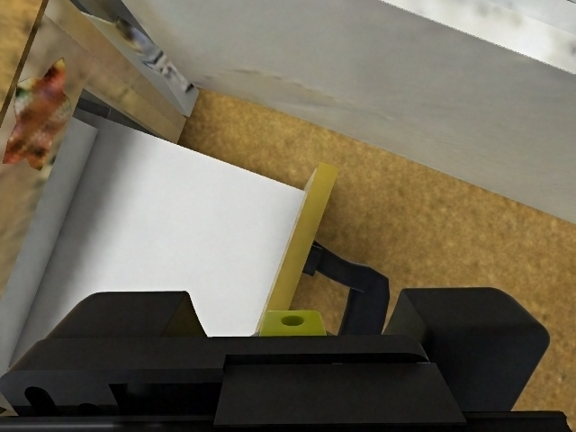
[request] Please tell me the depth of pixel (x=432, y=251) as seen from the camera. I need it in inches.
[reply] 15.2in
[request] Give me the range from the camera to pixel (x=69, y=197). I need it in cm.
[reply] 26.9cm
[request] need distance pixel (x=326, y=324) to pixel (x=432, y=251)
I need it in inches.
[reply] 7.2in
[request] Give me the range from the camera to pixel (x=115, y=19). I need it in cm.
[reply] 25.4cm
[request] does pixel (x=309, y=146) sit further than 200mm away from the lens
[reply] Yes
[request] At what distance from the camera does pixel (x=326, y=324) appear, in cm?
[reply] 38.7cm
